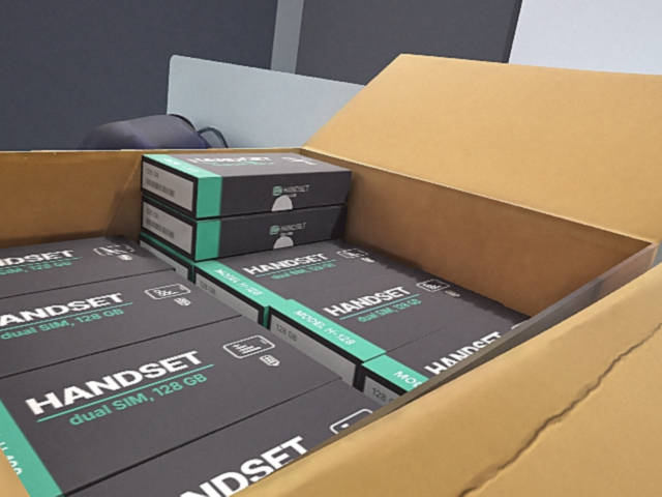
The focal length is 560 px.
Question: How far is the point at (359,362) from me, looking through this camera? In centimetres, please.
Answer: 38.9 cm

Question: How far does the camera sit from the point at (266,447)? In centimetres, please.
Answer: 28.7 cm

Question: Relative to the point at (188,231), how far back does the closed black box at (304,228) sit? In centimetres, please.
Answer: 8.8 cm

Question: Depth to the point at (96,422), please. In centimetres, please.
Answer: 28.8 cm

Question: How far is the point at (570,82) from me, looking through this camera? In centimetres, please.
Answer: 59.4 cm

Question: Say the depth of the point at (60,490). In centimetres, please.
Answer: 24.3 cm

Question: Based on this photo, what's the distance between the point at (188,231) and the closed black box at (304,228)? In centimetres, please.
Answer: 13.5 cm

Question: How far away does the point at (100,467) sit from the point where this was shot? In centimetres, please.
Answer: 25.9 cm

